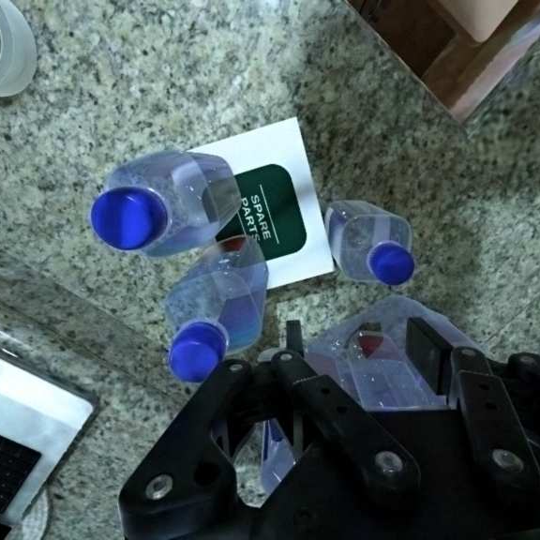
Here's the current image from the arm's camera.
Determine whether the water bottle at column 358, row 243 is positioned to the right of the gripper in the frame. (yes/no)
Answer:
Yes
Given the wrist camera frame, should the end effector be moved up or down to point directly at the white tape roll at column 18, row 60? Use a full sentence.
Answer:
In image space, the end effector points at the white tape roll after moving up.
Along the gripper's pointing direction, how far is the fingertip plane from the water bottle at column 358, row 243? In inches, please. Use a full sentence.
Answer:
Moving straight along its axis, the tool tip reaches the level of the water bottle at column 358, row 243 after 3.9 inches.
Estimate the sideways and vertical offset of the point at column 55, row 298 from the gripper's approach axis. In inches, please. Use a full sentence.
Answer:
Aligning the claw with the point at column 55, row 298 in gripper coordinates takes 13.0 inches left and 2.1 inches down.
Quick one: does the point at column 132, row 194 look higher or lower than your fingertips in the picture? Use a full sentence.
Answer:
The point at column 132, row 194 is higher in the picture.
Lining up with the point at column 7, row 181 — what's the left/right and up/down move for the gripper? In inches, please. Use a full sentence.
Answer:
Relative to where the gripper currently aims, the point at column 7, row 181 lies 14.5 inches left and 3.5 inches up.
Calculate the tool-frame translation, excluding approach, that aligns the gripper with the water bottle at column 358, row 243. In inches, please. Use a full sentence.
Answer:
To line the gripper up with the water bottle at column 358, row 243 in its own frame, it should move 1.0 inches right and 1.3 inches up.
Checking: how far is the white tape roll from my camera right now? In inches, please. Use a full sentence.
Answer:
Along the camera's viewing axis, the white tape roll is 12.0 inches out.
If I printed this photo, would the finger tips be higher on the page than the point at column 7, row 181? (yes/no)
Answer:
No.
